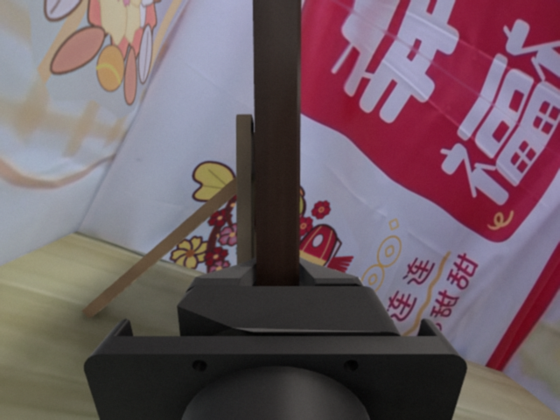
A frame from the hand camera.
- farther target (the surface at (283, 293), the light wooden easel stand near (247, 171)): light wooden easel stand near (247, 171)
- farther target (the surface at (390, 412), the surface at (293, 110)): surface at (293, 110)
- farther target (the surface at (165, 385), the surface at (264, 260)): surface at (264, 260)
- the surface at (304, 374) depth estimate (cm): 6.3
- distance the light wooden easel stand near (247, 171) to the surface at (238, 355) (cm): 13.9
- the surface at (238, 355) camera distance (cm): 6.3
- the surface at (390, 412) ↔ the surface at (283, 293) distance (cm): 4.5
